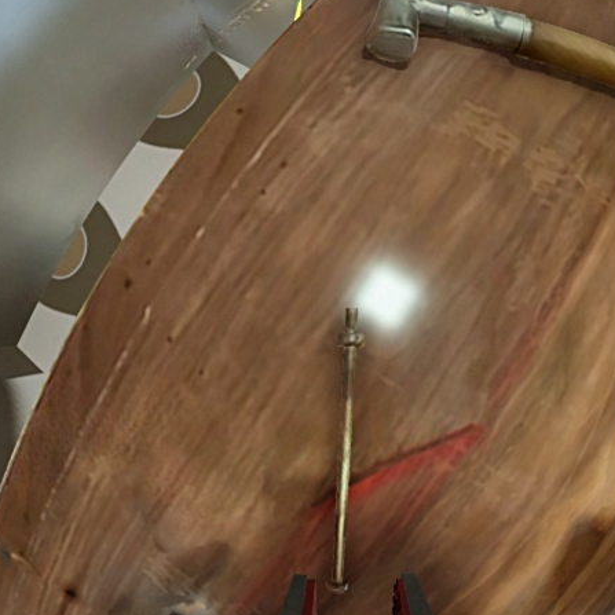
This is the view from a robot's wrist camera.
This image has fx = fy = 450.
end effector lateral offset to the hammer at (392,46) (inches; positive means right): 0.6
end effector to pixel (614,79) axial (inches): 1.1
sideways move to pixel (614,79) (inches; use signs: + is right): 4.7
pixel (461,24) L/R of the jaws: right
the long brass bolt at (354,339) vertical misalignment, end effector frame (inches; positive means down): -3.6
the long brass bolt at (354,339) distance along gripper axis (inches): 1.1
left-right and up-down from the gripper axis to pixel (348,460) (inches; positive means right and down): -0.1, -1.8
